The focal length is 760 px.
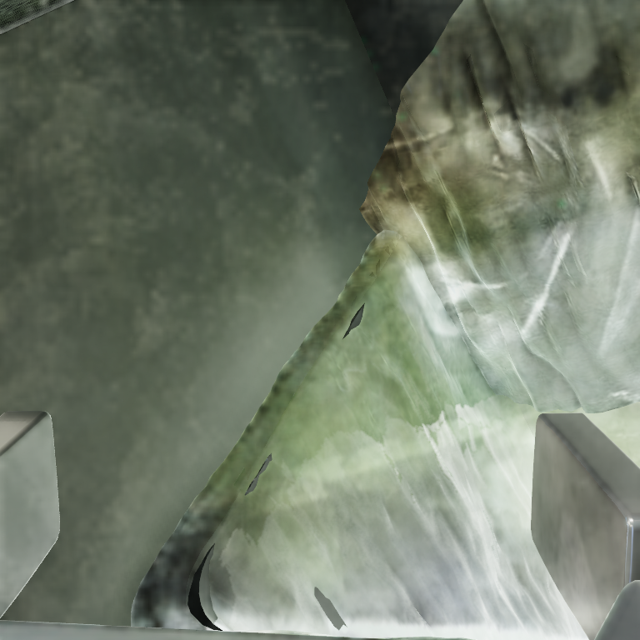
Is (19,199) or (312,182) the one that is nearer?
(19,199)

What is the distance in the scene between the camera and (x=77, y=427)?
0.344m

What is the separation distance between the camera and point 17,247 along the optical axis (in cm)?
33.4

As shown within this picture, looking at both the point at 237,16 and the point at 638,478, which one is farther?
the point at 237,16

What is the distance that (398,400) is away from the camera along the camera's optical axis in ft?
1.563

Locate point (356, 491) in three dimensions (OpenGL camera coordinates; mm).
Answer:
(21, -98, -432)

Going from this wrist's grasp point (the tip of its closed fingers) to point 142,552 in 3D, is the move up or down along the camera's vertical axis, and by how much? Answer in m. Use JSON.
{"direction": "down", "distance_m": 0.089}

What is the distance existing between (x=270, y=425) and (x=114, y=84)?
200 mm

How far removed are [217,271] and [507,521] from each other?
0.970 feet

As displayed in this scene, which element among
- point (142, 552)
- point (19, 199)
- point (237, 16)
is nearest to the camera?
point (19, 199)

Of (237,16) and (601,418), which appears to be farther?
(601,418)

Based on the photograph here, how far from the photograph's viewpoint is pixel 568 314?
1.582ft

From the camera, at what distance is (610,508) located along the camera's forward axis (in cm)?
8.7

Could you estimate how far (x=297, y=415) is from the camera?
1.331ft

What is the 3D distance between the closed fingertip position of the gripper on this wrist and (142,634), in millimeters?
90

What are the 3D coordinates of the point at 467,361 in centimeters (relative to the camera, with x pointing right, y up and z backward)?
(11.2, -3.1, -57.3)

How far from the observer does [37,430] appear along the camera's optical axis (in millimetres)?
112

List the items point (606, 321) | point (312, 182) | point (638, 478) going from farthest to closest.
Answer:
1. point (312, 182)
2. point (606, 321)
3. point (638, 478)

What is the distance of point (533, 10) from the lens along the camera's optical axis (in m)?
0.378

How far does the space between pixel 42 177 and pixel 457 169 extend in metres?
0.238

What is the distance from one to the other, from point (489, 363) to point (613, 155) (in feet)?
0.672

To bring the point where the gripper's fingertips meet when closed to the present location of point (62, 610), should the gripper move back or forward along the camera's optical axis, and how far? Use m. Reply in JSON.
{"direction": "forward", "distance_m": 0.191}

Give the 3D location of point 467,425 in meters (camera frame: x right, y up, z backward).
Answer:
(0.107, -0.077, -0.548)

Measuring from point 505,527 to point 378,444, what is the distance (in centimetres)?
17.1

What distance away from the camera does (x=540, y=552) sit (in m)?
0.115

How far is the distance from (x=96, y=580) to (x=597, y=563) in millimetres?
293

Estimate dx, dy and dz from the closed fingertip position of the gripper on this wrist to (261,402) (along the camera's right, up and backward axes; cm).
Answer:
(-3.2, -2.8, -33.5)
